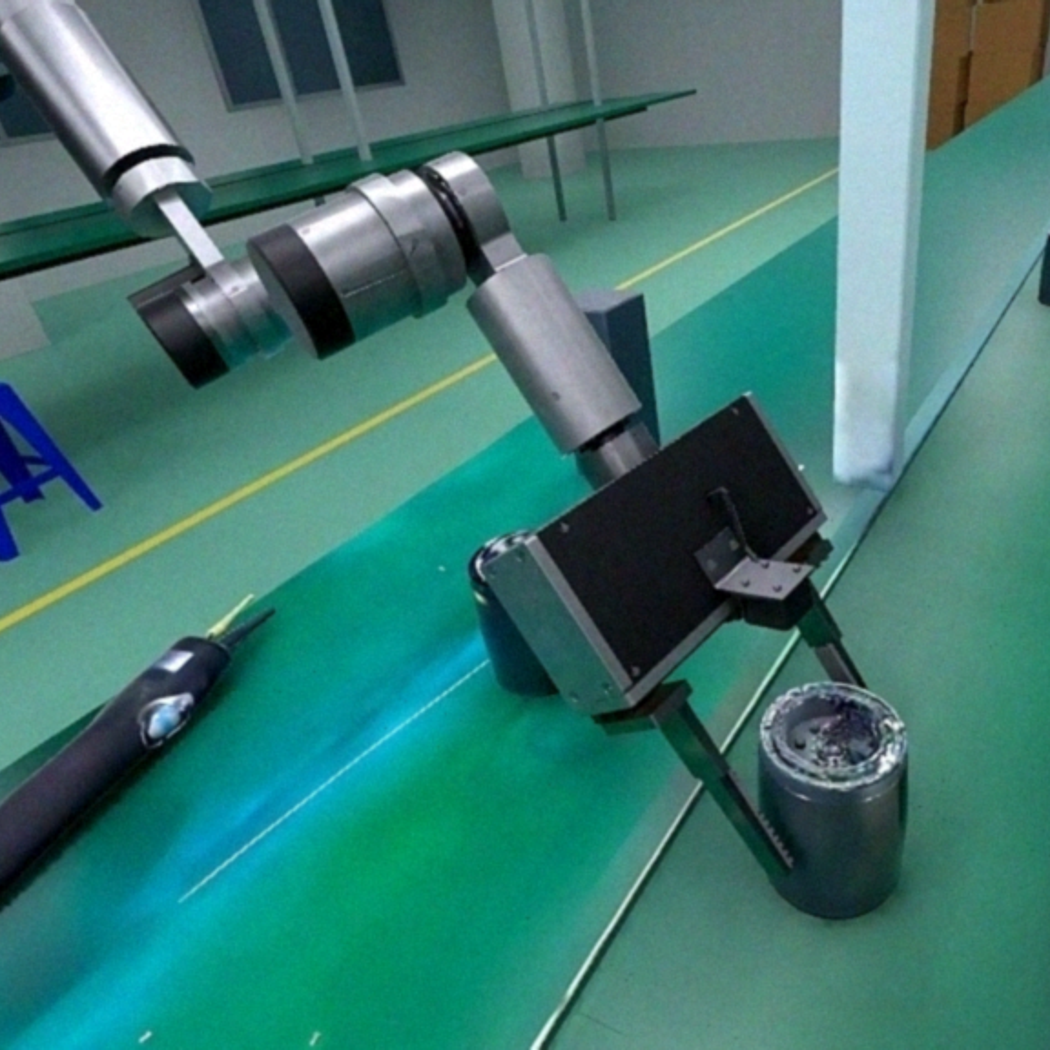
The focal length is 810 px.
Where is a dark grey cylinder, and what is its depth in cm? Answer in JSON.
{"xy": [850, 755], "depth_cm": 36.1}
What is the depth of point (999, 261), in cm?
125.9
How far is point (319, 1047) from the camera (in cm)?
35.6
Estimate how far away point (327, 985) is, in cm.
38.0
